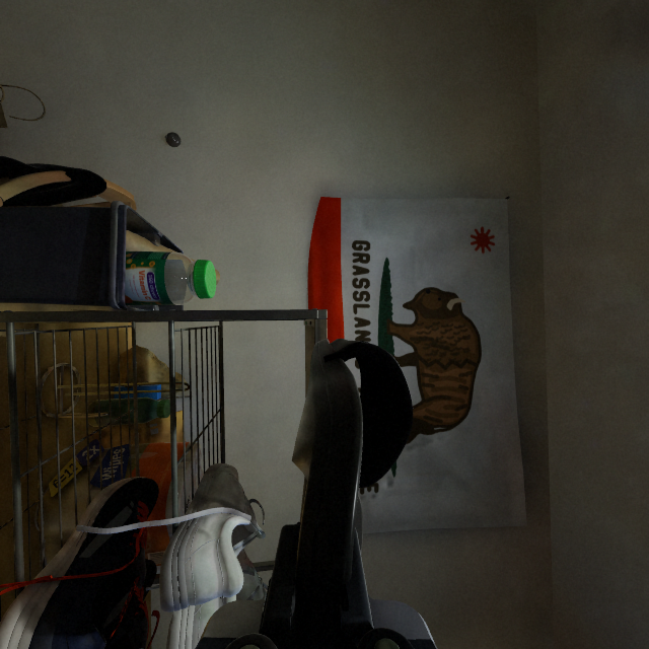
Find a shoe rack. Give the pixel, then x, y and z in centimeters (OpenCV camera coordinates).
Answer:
[316, 318], at (-1.1, -0.8, 39.8)

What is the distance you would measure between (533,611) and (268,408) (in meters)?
1.46

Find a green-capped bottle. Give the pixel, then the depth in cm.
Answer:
[143, 280], 38.0 cm

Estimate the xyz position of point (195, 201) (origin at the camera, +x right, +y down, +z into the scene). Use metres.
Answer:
(-0.502, -0.479, 1.076)

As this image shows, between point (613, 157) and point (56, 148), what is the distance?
2.01 m

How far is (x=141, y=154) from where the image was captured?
1057 millimetres

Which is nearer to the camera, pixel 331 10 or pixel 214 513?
pixel 214 513

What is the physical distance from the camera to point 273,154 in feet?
3.66

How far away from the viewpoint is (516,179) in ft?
4.07

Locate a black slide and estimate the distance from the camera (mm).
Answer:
[332,424], 108 mm

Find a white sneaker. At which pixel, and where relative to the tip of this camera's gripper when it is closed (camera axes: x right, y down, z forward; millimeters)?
(195, 547), offset (-161, 200, 253)

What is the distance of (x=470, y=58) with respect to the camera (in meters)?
1.23

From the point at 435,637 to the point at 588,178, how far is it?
193.2cm

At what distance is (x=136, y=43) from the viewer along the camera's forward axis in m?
1.06

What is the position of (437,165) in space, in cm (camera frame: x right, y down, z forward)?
(48.9, -68.7, 119.8)

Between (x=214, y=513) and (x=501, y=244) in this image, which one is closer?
(x=214, y=513)

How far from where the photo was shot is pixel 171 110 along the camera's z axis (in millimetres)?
1074

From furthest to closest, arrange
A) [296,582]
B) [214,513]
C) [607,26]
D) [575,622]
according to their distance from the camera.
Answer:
[575,622]
[607,26]
[214,513]
[296,582]

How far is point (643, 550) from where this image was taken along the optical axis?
0.90 meters

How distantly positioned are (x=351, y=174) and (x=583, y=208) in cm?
91.3

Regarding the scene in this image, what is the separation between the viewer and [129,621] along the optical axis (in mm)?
430
